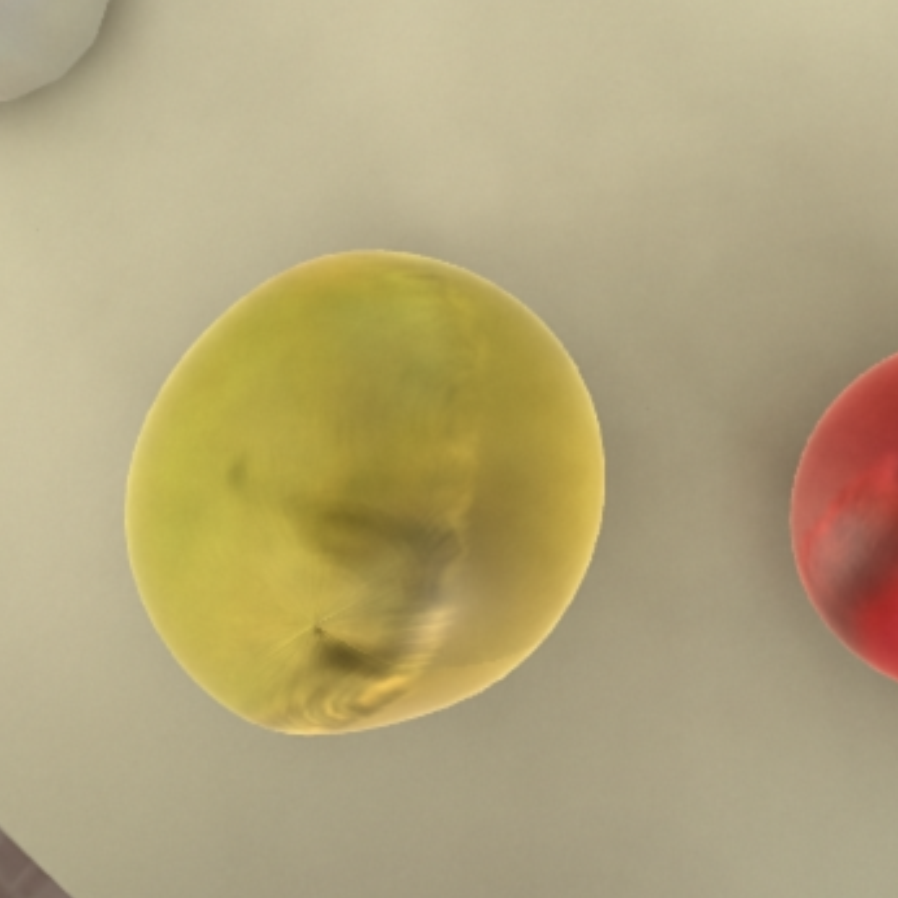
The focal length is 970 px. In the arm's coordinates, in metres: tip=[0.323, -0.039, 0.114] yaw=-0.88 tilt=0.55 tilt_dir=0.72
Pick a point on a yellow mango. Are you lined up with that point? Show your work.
Yellow mango: pixel (349, 481)
Going straight down, the gripper lands at: (493, 561)
Error right in the picture ≈ -0.022 m
Error up in the picture ≈ 0.013 m
Picture right, in the arm's axes = (cos(yaw), sin(yaw)) = (cos(-0.88), sin(-0.88)) = (0.637, -0.771)
Picture up, in the arm's axes = (-sin(yaw), cos(yaw)) = (0.771, 0.637)
Move = error right × picture right + error up × picture up = -0.022 × (0.637, -0.771) + 0.013 × (0.771, 0.637) = (-0.004, 0.025) m
Target = tip + move = (0.323, -0.039) + (-0.004, 0.025) = (0.319, -0.014) m
Distance to move = √((-0.004)² + 0.025²) = 0.025 m
Lined up (within 0.02 m)? 0.025 ≥ 0.02, so no
